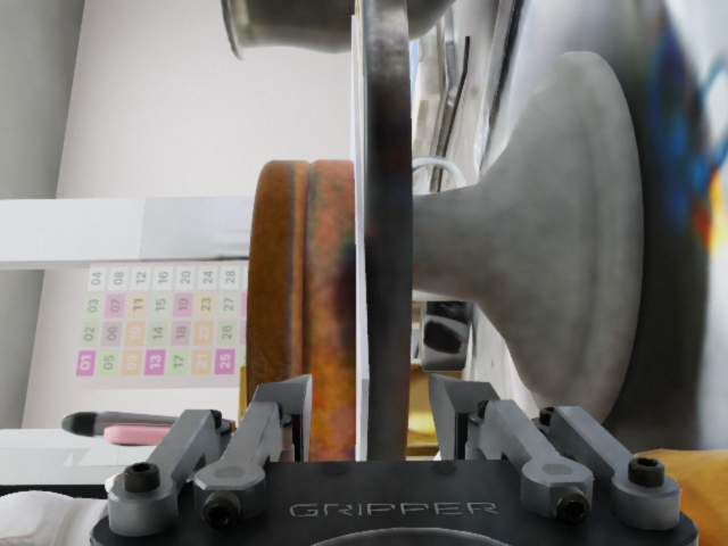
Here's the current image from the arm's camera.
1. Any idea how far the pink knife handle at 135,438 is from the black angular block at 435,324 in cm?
Approx. 31.1 cm.
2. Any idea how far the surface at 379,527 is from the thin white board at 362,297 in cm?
Approx. 11.4 cm.
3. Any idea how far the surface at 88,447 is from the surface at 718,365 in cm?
Approx. 133.1 cm.
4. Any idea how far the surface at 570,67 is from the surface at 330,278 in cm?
Approx. 17.0 cm.
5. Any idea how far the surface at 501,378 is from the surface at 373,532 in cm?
Approx. 50.7 cm.
